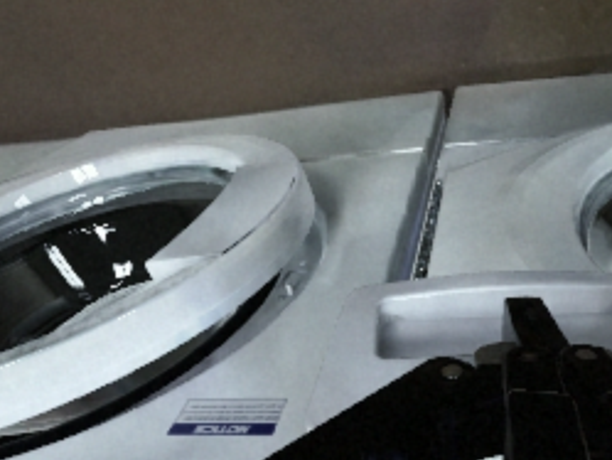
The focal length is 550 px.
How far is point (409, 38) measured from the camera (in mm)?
935

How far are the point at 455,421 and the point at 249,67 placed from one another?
100.8 cm

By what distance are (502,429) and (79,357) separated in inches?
12.83

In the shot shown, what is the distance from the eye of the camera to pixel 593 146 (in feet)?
1.668

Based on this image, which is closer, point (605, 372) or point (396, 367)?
point (605, 372)

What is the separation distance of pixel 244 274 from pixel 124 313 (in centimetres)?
8.7

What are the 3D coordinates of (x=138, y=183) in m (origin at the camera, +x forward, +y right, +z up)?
(0.771, -0.204, 0.056)

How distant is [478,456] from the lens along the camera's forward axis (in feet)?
0.367

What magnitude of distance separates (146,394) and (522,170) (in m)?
0.371

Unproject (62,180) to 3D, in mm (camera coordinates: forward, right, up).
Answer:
(780, -296, 57)

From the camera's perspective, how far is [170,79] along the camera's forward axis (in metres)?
1.118

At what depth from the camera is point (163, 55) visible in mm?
1098

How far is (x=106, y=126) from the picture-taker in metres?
1.216

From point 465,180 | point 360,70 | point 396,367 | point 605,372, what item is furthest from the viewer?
point 360,70

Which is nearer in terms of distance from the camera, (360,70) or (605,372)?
(605,372)

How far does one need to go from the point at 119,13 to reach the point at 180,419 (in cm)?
90.0

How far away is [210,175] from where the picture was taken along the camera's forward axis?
0.707 meters

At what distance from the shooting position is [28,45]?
1.177 metres

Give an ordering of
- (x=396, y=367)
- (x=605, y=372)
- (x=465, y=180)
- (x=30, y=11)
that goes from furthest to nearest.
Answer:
(x=30, y=11)
(x=465, y=180)
(x=396, y=367)
(x=605, y=372)

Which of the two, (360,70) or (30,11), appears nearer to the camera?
(360,70)

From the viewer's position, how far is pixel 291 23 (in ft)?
3.249

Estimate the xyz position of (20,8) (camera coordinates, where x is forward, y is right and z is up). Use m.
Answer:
(1.142, -0.489, 0.389)

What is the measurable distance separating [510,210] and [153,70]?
85.9 centimetres
